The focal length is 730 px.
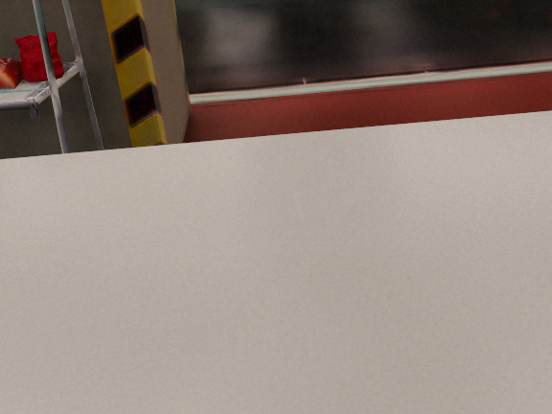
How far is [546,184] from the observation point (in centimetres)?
41.9

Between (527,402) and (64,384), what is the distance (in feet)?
0.61

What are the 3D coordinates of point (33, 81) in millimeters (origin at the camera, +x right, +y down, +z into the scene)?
(-595, -307, 1811)

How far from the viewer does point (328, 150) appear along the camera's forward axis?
1.593ft

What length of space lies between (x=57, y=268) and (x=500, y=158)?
27.1cm

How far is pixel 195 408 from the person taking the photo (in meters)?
0.29

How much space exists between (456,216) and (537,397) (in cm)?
14.0

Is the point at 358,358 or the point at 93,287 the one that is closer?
the point at 358,358

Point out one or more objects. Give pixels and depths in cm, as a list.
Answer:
- rack (8,96): 173.8 cm
- snack bag (11,72): 180.7 cm

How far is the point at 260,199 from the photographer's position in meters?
0.43

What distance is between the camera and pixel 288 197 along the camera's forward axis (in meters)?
0.43

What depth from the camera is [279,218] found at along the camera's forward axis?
1.354ft

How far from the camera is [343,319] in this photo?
1.074ft

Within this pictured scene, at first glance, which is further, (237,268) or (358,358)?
(237,268)

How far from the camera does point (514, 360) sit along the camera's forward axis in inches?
11.55

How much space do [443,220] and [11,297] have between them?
22.7 cm

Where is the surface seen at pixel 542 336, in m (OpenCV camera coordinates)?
(0.113, 0.055, 0.304)

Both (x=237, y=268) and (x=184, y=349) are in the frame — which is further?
(x=237, y=268)
